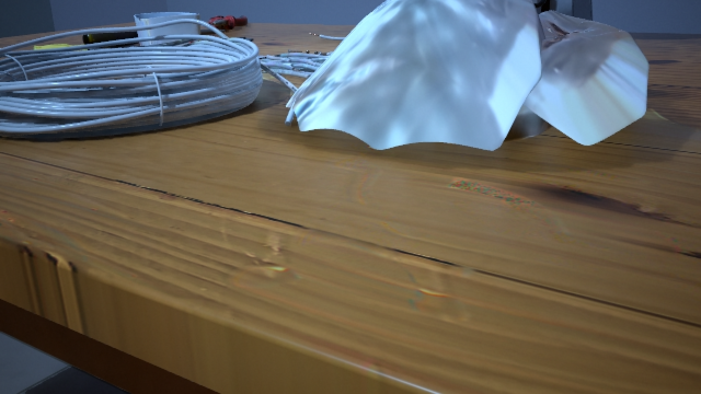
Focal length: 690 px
distance camera the surface at (x=59, y=96)
No need to be exact.
0.48 m
distance camera the white cable coil located at (x=164, y=77)
No need to be exact.
0.50 m
distance camera the surface at (x=481, y=89)
No need to be exact.
0.44 m
